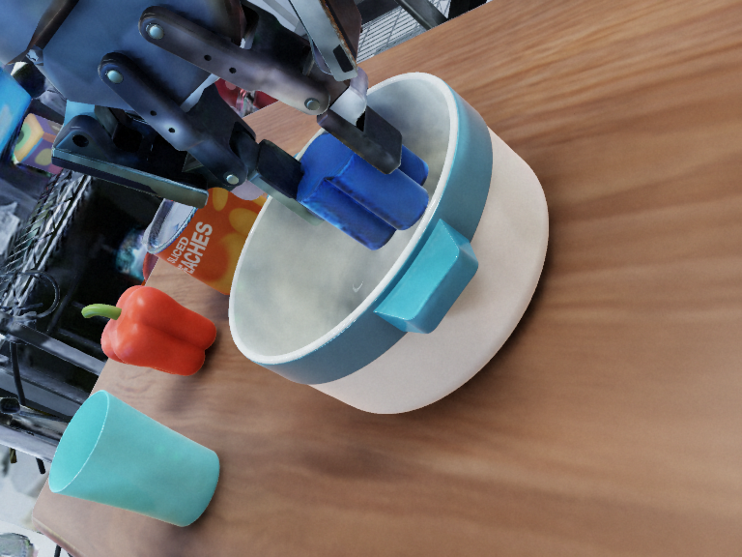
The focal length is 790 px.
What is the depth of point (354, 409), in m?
0.33
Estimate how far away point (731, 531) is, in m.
0.19
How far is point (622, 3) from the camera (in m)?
0.33
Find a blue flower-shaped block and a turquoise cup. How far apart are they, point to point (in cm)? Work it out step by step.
Blue flower-shaped block: at (375, 197), depth ≈ 30.5 cm
Turquoise cup: at (109, 461), depth ≈ 34.4 cm
Difference in the image plane ≈ 16.1 cm
Depth difference = 34.4 - 30.5 = 3.9 cm
Total distance = sqrt(difference in the image plane^2 + depth difference^2) = sqrt(16.1^2 + 3.9^2) = 16.6 cm
